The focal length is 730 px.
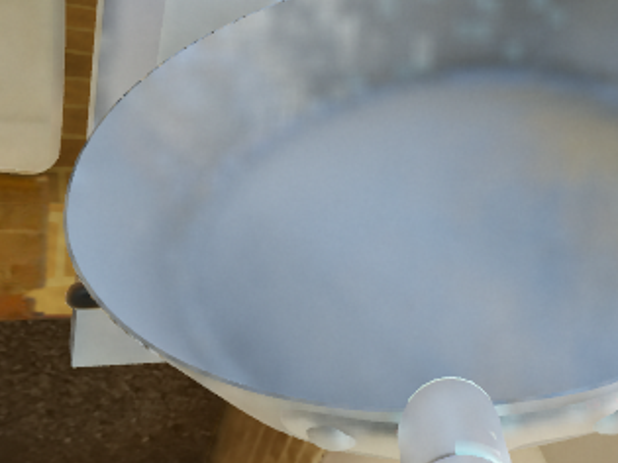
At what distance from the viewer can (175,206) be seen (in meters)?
0.356

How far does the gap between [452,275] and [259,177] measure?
12.7cm

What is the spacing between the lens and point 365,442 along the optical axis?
0.626 ft

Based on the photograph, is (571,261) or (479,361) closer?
(479,361)

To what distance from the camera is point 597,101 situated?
372 millimetres

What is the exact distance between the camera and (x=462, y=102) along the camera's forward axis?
39.7 centimetres

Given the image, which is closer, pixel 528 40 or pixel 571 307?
pixel 571 307

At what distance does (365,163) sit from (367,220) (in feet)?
0.151

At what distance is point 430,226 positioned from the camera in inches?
12.71

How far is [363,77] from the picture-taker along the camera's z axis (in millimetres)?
422

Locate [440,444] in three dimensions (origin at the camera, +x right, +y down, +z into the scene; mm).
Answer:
(26, 42, 139)

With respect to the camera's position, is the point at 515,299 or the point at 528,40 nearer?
the point at 515,299

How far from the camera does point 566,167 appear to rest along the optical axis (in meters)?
0.335

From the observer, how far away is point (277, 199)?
36.3 cm

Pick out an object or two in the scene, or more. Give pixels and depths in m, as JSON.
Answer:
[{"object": "grey pan", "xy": [446, 165], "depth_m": 0.356}]

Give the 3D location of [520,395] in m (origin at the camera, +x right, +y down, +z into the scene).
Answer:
(0.072, 0.055, 0.239)

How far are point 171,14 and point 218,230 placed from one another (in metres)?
0.171

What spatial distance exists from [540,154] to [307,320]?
14.5 cm
